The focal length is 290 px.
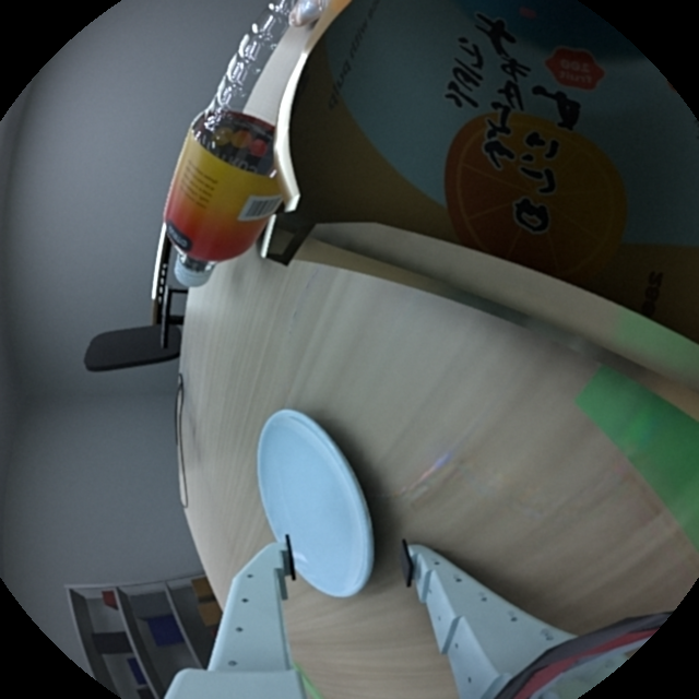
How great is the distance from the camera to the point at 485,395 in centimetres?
6.6

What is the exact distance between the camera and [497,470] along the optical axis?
62 mm

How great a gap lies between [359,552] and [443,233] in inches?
4.25

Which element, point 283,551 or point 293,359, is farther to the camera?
point 293,359

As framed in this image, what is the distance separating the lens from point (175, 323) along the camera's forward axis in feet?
3.459

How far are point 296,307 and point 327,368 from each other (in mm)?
38

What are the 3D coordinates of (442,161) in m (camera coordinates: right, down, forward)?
(0.020, -0.041, 0.051)

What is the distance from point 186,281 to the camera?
19.2cm

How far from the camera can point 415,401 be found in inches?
3.27

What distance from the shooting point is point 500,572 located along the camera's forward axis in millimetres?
55

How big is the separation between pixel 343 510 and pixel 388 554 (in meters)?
0.025

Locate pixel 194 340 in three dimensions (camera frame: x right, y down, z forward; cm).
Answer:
(-21.0, -1.3, 35.2)

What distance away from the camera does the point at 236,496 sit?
0.222 m

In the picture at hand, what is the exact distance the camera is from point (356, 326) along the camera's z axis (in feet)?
0.340

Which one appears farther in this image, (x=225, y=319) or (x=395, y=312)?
(x=225, y=319)

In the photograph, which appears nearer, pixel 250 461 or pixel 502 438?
pixel 502 438

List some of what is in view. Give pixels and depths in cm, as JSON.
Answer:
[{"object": "small white saucer plate", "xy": [291, 473], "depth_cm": 13.2}]

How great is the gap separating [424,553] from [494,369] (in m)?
0.057
